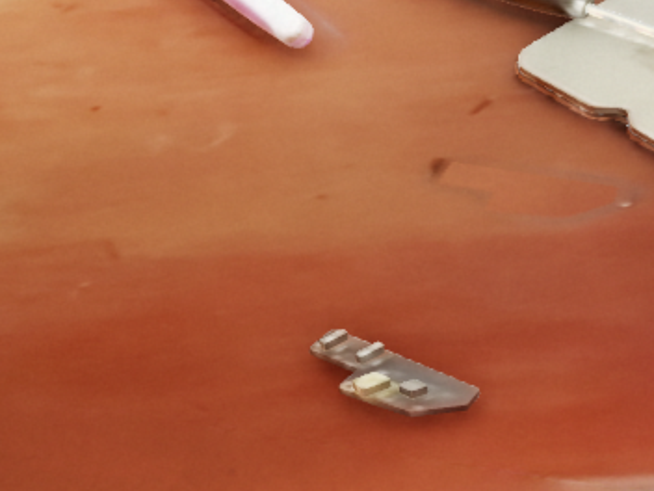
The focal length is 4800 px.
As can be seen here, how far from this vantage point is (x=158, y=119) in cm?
115.5

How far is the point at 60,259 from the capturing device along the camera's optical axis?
43.88 inches

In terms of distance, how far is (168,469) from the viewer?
1.051m

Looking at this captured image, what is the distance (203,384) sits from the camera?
3.522 ft

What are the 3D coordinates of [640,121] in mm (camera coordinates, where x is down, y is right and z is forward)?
(-29, 74, 1131)

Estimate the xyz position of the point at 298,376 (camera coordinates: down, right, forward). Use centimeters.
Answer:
(2.9, -0.6, 107.3)

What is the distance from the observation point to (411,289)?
3.589 feet

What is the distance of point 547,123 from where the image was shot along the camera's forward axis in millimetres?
1140

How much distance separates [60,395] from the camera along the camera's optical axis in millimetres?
1075

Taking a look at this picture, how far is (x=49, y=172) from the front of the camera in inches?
44.97

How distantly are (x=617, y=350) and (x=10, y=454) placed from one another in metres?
0.137

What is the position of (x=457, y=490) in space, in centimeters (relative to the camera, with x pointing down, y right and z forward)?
(5.3, 2.8, 103.7)

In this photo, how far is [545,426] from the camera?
1051 mm
